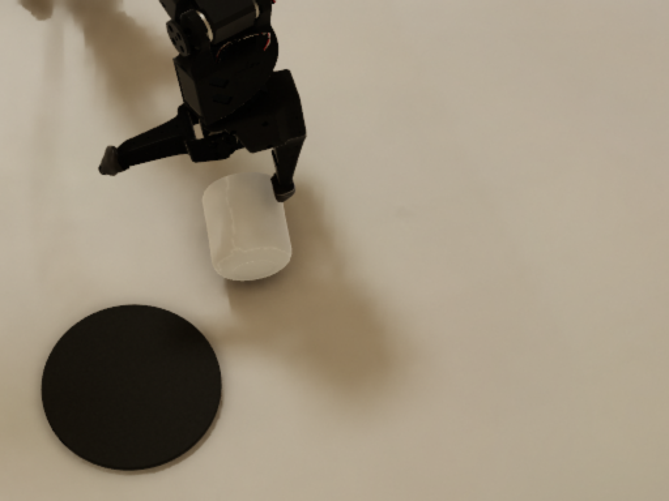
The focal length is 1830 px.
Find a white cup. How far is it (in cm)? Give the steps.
Location: (260, 247)
Edge pixels: (236, 173), (256, 279)
Size in the image = √((256 − 236)² + (279 − 173)²) = 108 px
True size ≈ 7.7 cm
Depth = focal length × true size / size in the image = 1830 × 7.7 / 108 = 130.5 cm
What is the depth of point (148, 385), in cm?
123.4
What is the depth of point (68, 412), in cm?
122.2
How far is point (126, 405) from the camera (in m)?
1.227
